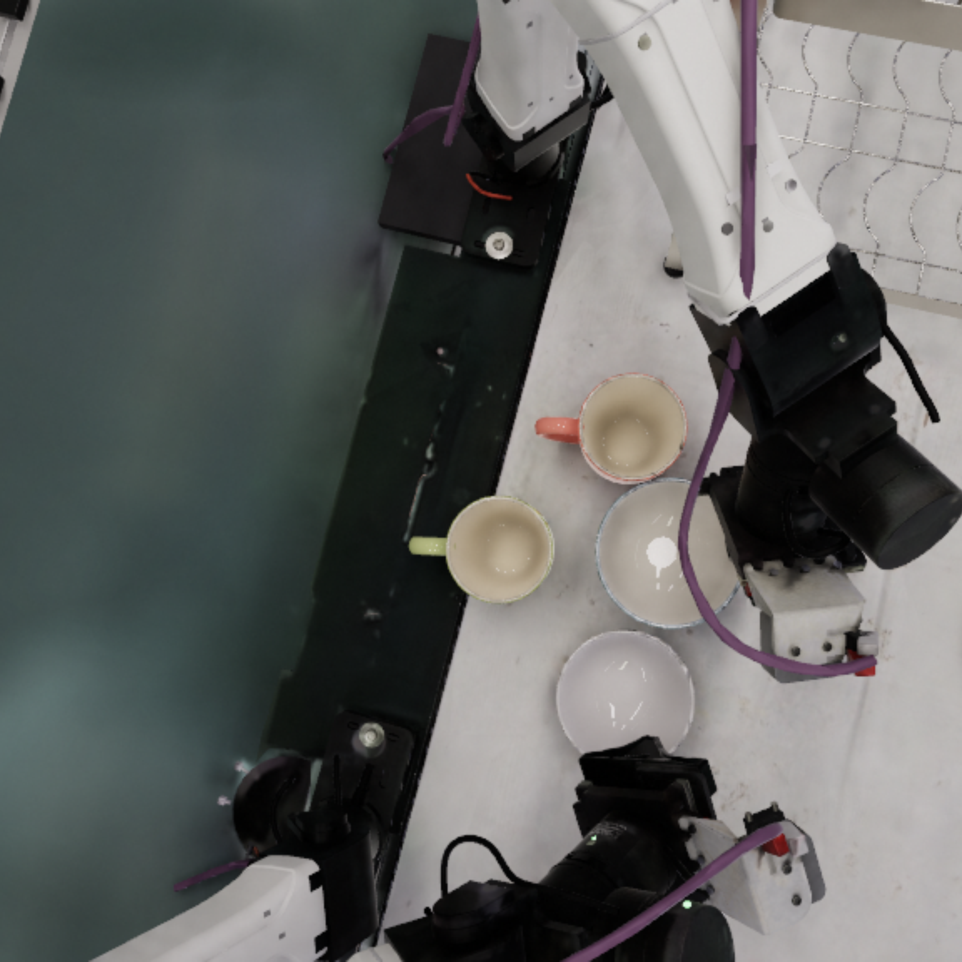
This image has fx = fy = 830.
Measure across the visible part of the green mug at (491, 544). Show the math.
Real size ~ 8.2 cm
Edge pixels: (456, 518), (542, 581)
Size in pixels = sqrt((542 - 456)**2 + (581 - 518)**2) = 107 px
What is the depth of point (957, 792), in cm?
69.6
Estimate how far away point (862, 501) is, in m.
0.426
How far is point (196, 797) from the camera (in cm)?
73.1
